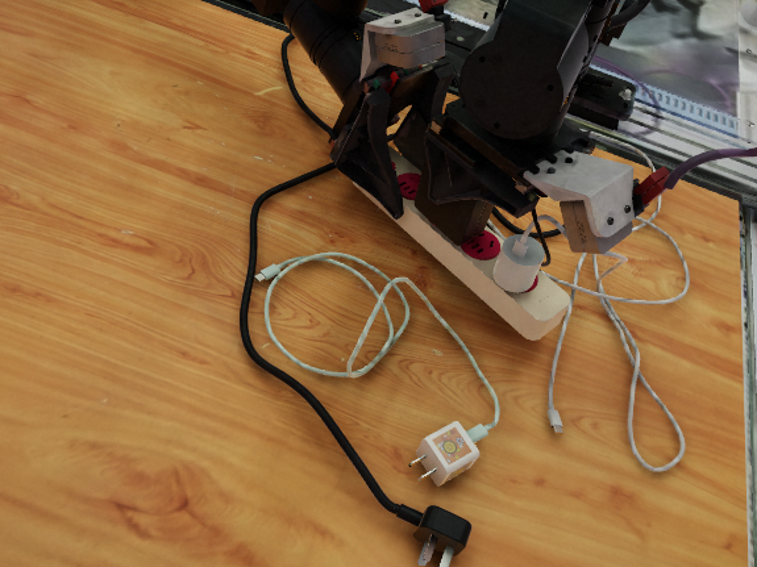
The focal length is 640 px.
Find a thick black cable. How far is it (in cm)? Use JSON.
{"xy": [245, 332], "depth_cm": 52.1}
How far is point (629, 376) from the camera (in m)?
0.585
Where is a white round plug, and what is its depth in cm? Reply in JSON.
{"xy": [519, 269], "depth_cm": 51.1}
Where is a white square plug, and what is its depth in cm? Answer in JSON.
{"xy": [448, 445], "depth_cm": 47.4}
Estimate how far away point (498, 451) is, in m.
0.516
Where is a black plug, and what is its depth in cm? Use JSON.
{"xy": [437, 524], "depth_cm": 43.5}
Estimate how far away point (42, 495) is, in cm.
42.9
